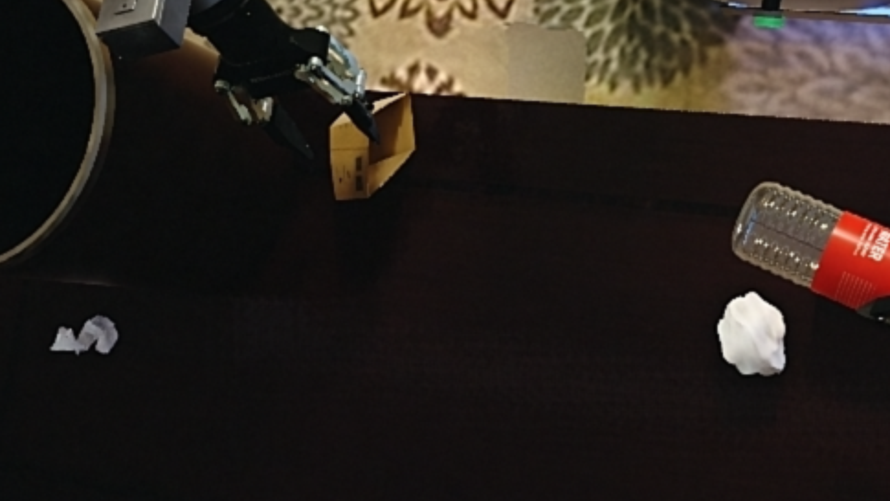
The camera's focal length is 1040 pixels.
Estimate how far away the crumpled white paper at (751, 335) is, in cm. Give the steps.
Real size ~ 6.0 cm
Edge pixels: (751, 292), (751, 373)
Apparent size = 373 - 292 = 81 px
Depth = focal length * real size / apparent size = 1040 * 6.0 / 81 = 77.0 cm
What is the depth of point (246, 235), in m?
0.886
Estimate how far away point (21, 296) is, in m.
0.997
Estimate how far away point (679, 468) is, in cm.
78.9
